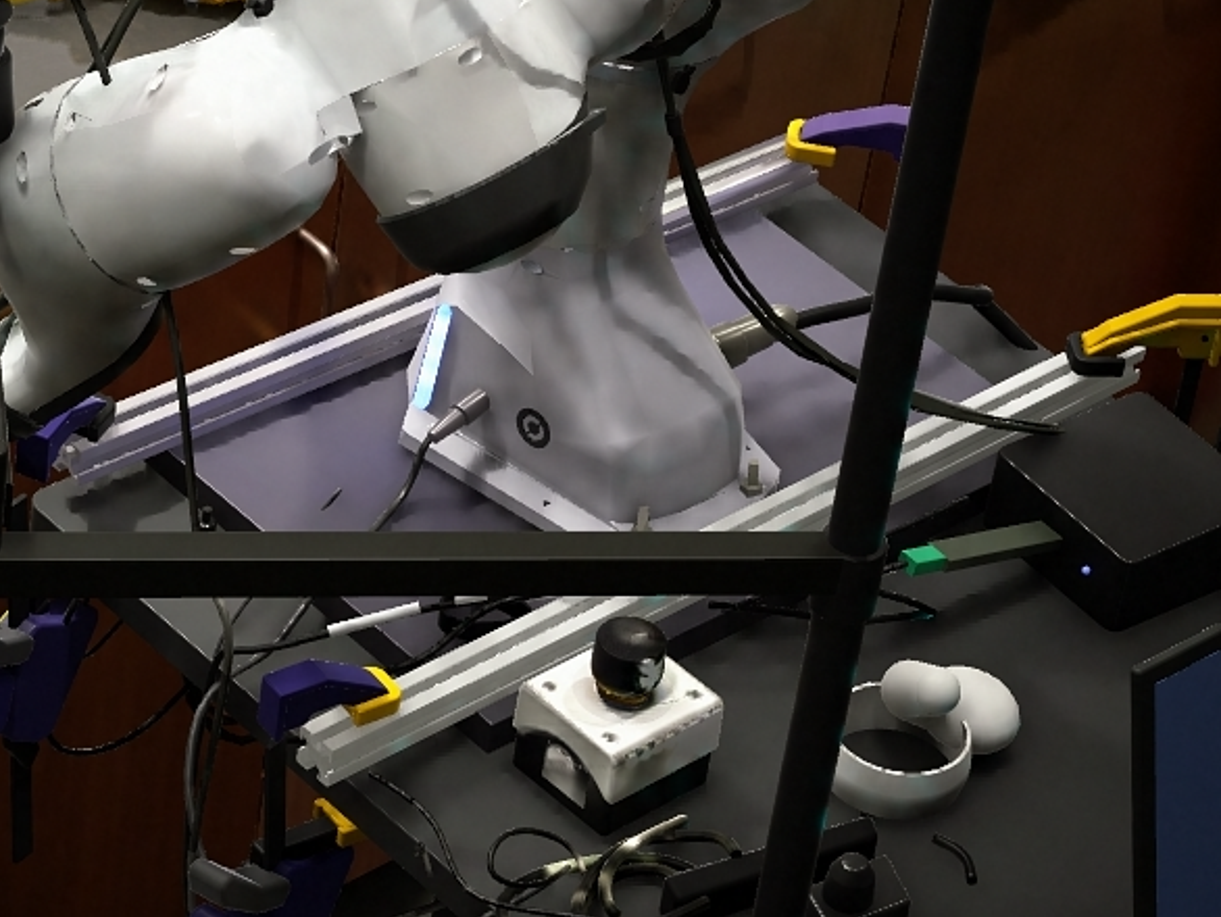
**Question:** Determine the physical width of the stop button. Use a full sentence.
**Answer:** The width of the stop button is 0.10 m.

